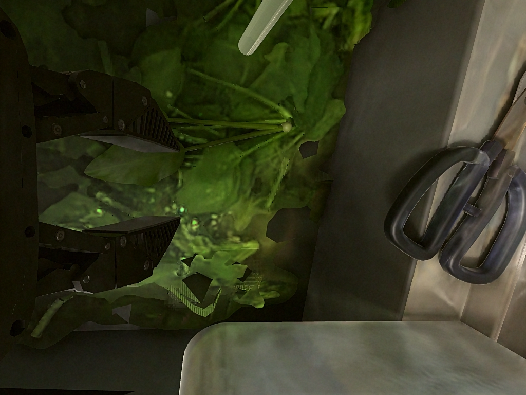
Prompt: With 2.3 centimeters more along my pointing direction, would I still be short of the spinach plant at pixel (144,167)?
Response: yes

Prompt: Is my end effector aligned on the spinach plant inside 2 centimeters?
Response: no

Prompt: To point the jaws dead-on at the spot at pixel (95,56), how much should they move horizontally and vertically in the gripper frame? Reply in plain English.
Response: Move 6.2 centimeters left and 10.1 centimeters up.

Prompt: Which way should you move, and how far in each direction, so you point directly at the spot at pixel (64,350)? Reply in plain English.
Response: 10.8 centimeters left and 14.8 centimeters down, then it's aligned.

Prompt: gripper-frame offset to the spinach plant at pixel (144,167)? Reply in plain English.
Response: Using the gripper's own axes, the move from the fingertips to the spinach plant at pixel (144,167) is 3.2 centimeters left, 1.5 centimeters up and 3.5 centimeters forward.

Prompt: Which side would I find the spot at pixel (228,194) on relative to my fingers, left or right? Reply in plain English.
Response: Right, that's it.

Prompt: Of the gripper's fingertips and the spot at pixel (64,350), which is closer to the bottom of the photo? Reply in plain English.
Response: The spot at pixel (64,350) is closer to the bottom edge than the gripper's fingertips.

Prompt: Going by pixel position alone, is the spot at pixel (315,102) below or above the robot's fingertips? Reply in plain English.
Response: The spot at pixel (315,102) appears above the robot's fingertips in the 2D image.

